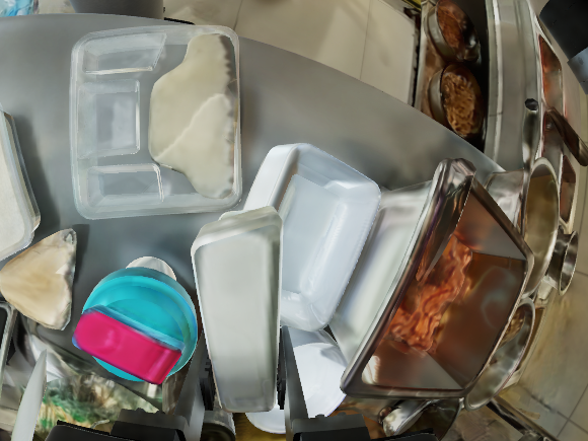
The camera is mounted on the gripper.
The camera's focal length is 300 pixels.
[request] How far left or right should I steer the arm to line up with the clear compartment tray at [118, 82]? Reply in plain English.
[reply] To line the gripper up with the clear compartment tray at [118, 82], it needs to move 13.7 centimetres to the left.
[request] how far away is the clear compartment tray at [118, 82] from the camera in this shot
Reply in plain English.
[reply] The clear compartment tray at [118, 82] sits 24.5 centimetres from the camera.
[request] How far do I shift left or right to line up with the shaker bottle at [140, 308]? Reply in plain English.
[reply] To line the gripper up with the shaker bottle at [140, 308], it needs to move 7.4 centimetres to the left.
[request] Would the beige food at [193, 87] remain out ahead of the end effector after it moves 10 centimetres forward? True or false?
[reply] true
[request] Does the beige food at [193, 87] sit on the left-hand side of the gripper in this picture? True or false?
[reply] true
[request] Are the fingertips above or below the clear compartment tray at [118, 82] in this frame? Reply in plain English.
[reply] In the frame, the fingertips are below the clear compartment tray at [118, 82].
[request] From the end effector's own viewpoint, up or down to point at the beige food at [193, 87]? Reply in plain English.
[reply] Seen from the hand camera, aiming at the beige food at [193, 87] calls for a shift up.
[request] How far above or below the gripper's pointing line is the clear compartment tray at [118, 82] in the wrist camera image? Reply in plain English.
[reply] In the gripper's frame, the clear compartment tray at [118, 82] sits relative to its pointing line, up or down, at 17.1 centimetres up.
